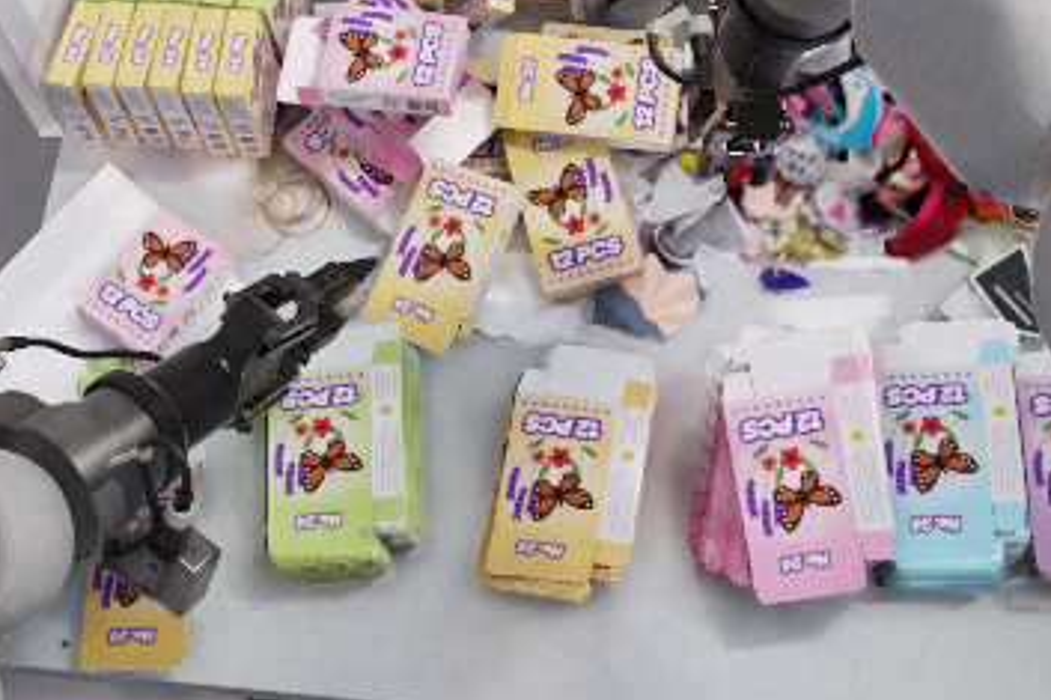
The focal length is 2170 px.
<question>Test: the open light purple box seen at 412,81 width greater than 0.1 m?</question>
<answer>No</answer>
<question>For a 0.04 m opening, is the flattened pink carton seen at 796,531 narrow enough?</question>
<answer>No</answer>
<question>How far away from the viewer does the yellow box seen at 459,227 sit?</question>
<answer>1.4 m</answer>
